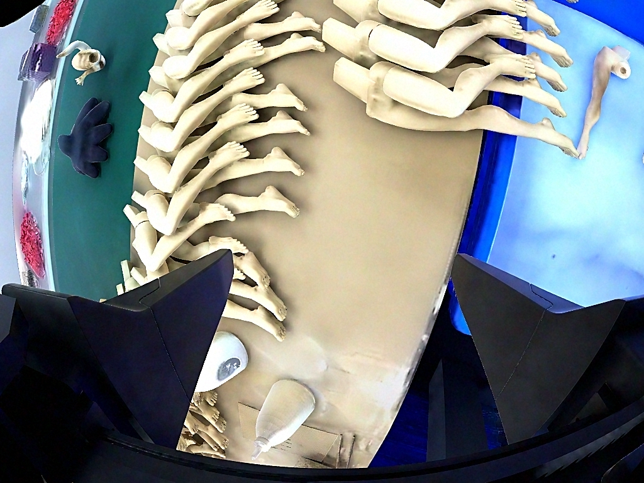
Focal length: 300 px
Q1. Where along the depth axis is the spot at <265, 310>, counting from the camera? Tell me briefly.
A1. The spot at <265, 310> sits about 29.3 cm away.

Q2. Depth estimate for the spot at <266, 81>, please. Tell me briefly.
A2. I'd estimate 25.7 cm.

Q3. Which is nearer to the camera, would you say: the blue tray @ <478, 241> or the spot at <316, 425>? Tell me briefly.
A3. The blue tray @ <478, 241> is closer to the camera.

Q4. How far back from the lens is the spot at <431, 307>? Tell me briefly.
A4. The spot at <431, 307> sits about 25.2 cm away.

